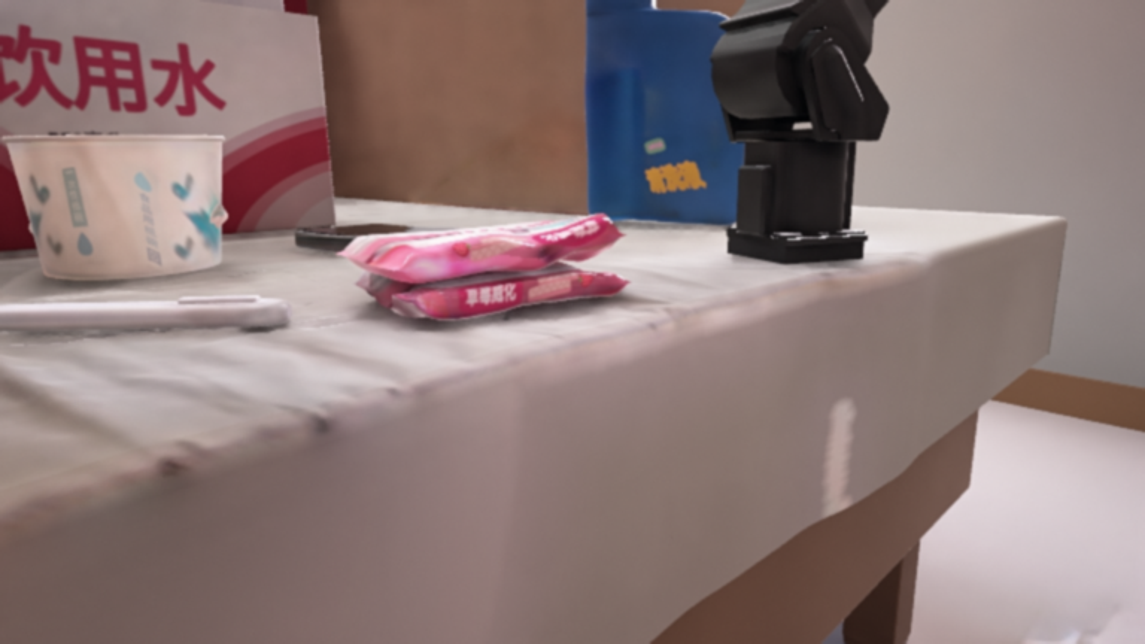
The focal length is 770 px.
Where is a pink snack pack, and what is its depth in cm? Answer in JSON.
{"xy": [521, 243], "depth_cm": 32.5}
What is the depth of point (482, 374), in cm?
24.3
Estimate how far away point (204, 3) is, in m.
0.616
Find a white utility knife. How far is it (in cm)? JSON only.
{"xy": [51, 319], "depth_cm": 29.2}
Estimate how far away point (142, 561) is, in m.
0.172
